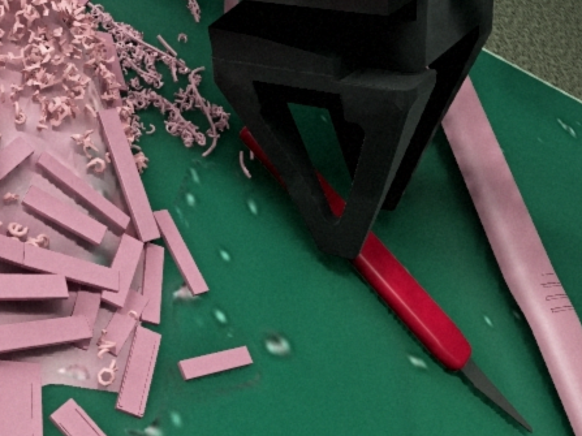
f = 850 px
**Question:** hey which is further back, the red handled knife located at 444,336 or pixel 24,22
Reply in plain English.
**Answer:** the red handled knife located at 444,336

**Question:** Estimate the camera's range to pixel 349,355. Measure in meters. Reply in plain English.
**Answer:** Approximately 0.290 meters.

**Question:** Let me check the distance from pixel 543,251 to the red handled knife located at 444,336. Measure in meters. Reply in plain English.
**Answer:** My estimate is 0.079 meters.

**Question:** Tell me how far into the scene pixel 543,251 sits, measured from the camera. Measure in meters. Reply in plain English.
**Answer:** Estimated at 0.364 meters.

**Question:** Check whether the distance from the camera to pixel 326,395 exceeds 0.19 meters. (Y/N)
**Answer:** Y

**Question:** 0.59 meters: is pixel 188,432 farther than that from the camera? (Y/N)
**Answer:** N

